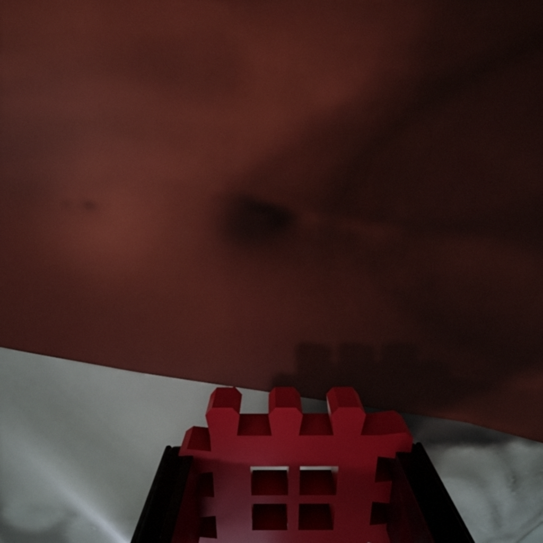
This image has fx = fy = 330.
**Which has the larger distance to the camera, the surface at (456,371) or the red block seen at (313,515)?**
the surface at (456,371)

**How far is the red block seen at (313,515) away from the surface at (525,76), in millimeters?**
about 113 mm

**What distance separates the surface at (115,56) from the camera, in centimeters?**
about 8 cm

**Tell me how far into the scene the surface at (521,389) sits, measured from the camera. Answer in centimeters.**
about 10 cm

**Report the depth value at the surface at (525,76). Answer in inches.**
about 3 in

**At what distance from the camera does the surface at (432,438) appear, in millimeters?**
about 107 mm

